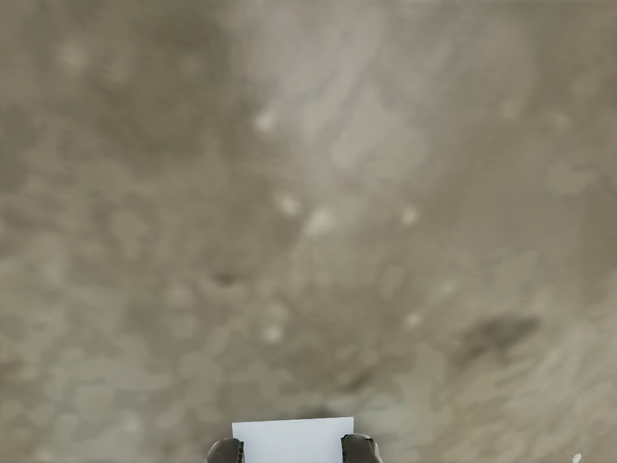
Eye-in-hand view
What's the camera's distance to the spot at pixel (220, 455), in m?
0.089
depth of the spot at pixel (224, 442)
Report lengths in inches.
3.6
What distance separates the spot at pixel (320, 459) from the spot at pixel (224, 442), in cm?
1.7
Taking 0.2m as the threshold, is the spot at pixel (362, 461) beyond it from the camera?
nope
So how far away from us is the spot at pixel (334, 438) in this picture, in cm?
9.6
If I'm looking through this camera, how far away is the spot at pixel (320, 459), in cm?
9.7
